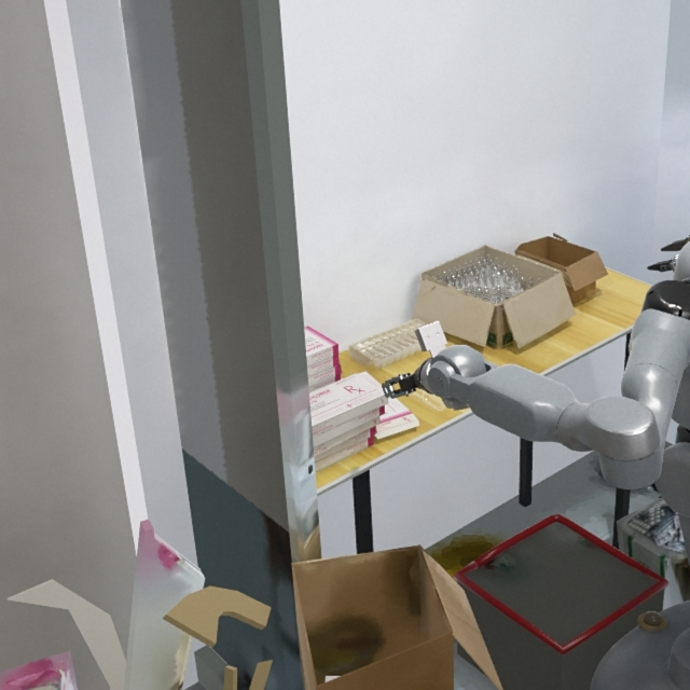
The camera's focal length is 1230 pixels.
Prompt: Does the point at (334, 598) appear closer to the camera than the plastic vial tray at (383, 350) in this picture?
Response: yes

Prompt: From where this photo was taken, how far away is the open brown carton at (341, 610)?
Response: 2.34 meters

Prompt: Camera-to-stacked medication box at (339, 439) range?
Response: 2.44 meters

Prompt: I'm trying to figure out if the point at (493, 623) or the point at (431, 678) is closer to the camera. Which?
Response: the point at (431, 678)

